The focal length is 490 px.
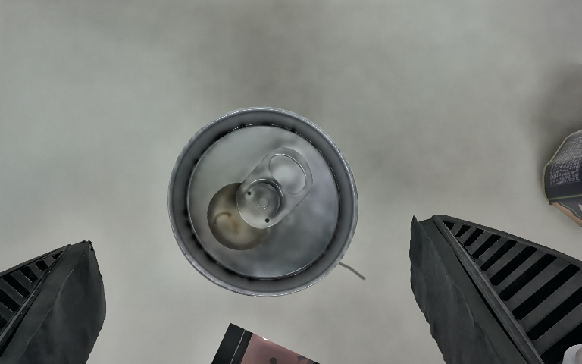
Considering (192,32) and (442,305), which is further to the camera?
(192,32)

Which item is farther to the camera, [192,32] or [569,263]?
[192,32]

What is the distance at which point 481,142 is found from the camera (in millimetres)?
300

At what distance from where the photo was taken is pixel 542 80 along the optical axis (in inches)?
11.93

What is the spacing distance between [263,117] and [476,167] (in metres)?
0.198

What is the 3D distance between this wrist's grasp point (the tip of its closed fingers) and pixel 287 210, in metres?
0.019

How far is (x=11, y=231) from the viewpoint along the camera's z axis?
0.289 m

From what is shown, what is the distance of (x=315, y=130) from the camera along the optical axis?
0.140 metres

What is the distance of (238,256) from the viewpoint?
0.140m

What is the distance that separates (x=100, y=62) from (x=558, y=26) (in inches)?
11.15

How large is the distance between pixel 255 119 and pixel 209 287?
0.562ft

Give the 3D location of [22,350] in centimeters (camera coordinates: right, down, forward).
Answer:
(-4.9, 3.1, 8.9)

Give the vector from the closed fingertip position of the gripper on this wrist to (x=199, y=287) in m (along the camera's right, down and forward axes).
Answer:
(-0.045, 0.040, 0.160)

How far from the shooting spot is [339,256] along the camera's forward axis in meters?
0.137

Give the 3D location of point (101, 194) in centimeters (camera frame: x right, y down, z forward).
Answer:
(-11.3, 0.7, 29.1)

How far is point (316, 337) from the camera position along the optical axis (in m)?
0.289

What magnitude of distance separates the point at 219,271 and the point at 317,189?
37 mm

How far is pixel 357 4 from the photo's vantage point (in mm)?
303

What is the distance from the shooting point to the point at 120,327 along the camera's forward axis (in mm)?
287

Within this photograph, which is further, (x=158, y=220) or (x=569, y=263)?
(x=158, y=220)

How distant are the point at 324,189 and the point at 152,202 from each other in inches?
6.92

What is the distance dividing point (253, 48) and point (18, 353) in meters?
0.241

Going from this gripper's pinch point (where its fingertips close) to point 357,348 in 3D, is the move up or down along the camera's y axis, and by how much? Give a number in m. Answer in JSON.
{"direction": "down", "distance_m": 0.076}

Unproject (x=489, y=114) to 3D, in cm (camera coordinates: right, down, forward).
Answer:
(12.1, -4.2, 30.1)

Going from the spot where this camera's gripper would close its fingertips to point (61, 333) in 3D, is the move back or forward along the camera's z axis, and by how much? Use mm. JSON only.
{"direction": "back", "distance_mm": 27}
